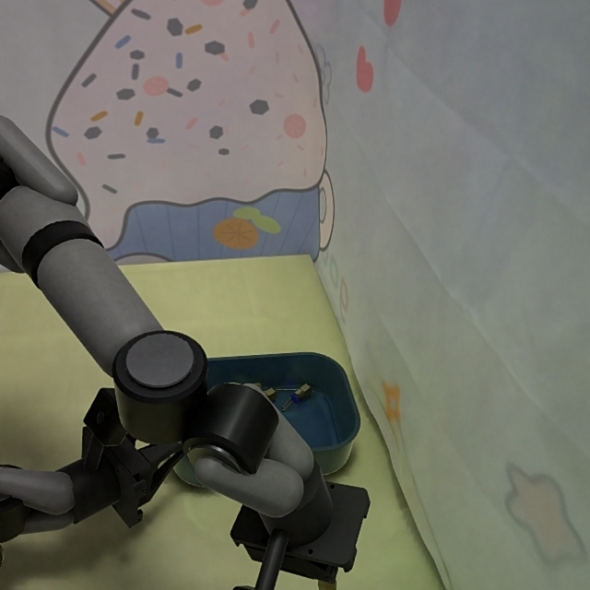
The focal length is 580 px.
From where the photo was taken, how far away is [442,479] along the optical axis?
1.936 feet

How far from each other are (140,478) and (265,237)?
25.48 inches

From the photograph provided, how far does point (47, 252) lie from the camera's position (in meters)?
0.465

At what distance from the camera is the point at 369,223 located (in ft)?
2.374

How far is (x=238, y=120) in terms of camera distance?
1001mm

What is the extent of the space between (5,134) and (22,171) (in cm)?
3.6

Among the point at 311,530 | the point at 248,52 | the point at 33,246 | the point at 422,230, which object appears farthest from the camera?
the point at 248,52

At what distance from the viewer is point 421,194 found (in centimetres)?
56.6

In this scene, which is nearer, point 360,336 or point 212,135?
point 360,336

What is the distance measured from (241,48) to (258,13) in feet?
0.195

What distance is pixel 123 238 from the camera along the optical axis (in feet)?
3.546

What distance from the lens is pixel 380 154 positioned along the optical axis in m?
0.658

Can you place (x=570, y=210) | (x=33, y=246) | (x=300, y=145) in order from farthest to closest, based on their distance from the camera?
(x=300, y=145) > (x=33, y=246) > (x=570, y=210)

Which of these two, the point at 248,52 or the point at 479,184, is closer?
the point at 479,184

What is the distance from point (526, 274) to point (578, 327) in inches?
2.29

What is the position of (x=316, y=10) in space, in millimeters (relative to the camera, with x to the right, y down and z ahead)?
(32, -421, 859)

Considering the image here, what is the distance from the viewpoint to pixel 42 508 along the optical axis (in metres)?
0.549

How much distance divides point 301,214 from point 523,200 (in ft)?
2.275

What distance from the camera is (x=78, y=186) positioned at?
0.981 m

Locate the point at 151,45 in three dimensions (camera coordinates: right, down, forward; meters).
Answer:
(-0.217, -0.378, 0.880)

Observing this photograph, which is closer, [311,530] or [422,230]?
[311,530]

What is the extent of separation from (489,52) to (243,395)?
1.026ft

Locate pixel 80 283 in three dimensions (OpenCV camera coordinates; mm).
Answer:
(-162, -9, 440)
